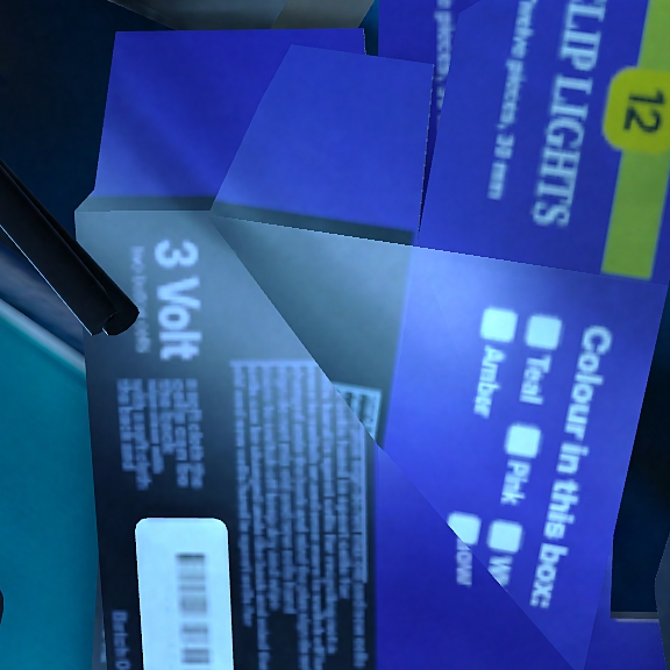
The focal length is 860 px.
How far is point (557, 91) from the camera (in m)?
0.115
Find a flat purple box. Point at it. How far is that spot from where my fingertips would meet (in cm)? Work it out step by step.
Where the fingertips would meet: pixel (325, 559), depth ≈ 11.4 cm
Flat purple box: pixel (528, 185), depth ≈ 11.6 cm
Ahead = object depth - fingertip depth = 11.6 - 11.4 = 0.2 cm
Right of the fingertips ≈ 2.7 cm
Down from the fingertips ≈ -5.0 cm
Straight-line distance = √(ahead² + right² + down²) = √(0.2² + 2.7² + (-5.0)²) = 5.7 cm
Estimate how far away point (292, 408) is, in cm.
12.4
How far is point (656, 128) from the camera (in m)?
0.114
